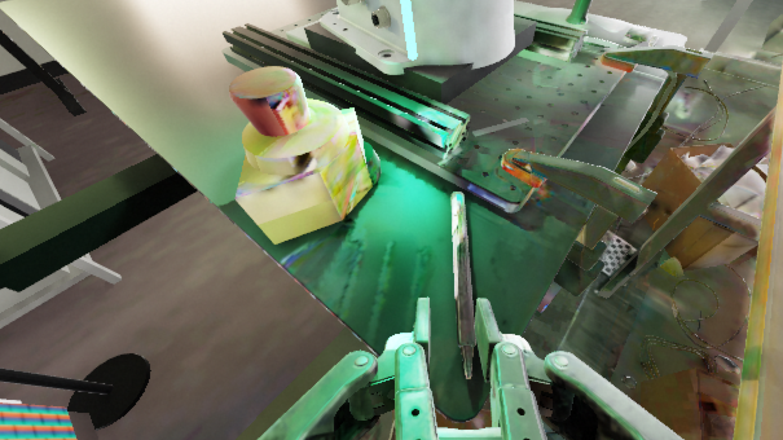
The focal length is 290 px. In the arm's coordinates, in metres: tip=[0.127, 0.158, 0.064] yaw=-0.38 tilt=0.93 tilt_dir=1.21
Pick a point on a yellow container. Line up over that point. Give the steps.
Yellow container: at (329, 168)
Spot straight below the gripper: (451, 323)
Offset right in the image ≈ -0.080 m
Offset up in the image ≈ 0.087 m
Image right, in the arm's axes = (cos(yaw), sin(yaw)) = (cos(-0.38), sin(-0.38)) = (0.929, -0.371)
Image up, in the arm's axes = (-sin(yaw), cos(yaw)) = (0.371, 0.929)
Move = offset right * image right + offset up * image up = -0.080 * (0.929, -0.371) + 0.087 * (0.371, 0.929) = (-0.042, 0.111) m
Target = tip + move = (0.127, 0.158) + (-0.042, 0.111) = (0.085, 0.269) m
Distance to move = sqrt((-0.042)^2 + 0.111^2) = 0.119 m
Lined up before the move (within 0.02 m)? 0.119 >= 0.02, so no
